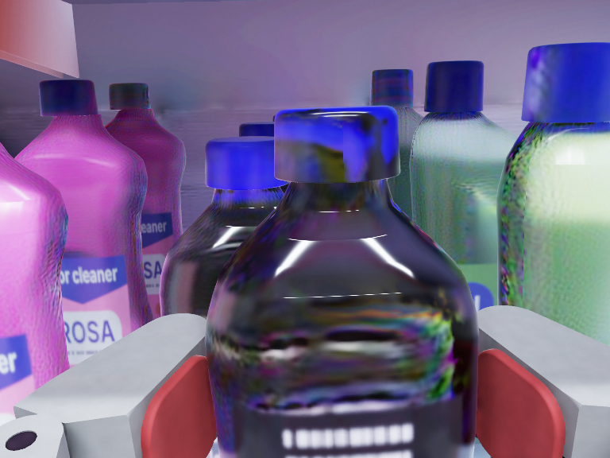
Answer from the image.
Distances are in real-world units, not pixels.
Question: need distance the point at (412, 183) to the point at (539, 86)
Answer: Around 12.9 cm.

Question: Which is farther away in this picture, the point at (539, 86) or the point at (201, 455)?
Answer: The point at (539, 86).

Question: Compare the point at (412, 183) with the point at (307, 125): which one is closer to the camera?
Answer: The point at (307, 125).

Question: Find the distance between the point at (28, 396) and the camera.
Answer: Around 13.3 cm.

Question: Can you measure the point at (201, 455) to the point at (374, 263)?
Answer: Around 7.0 cm.

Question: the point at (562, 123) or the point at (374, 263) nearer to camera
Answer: The point at (374, 263).

